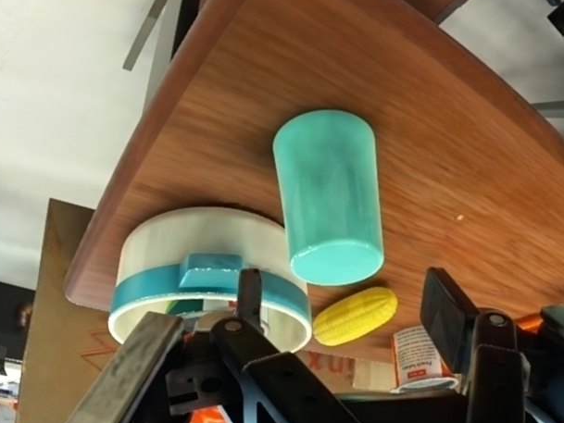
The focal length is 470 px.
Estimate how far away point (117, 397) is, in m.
0.090
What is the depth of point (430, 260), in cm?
32.6
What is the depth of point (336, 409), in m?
0.085
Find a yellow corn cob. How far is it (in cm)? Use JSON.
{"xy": [348, 313], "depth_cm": 35.9}
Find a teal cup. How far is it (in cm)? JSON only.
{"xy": [334, 210], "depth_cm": 17.9}
